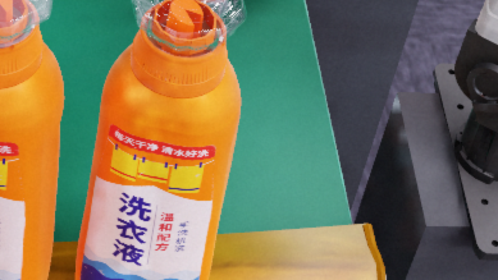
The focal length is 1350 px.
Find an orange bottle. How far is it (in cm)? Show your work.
Location: (152, 248)
Edges: (90, 174), (224, 195)
Size in the image = √((224 − 90)² + (195 − 174)²) = 136 px
Physical size ≈ 8.4 cm
Distance = focal length × physical size / size in the image = 1350 × 8.4 / 136 = 83.4 cm
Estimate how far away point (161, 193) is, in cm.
81.9
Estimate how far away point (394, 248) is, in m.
1.132
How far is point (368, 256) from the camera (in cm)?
101.1
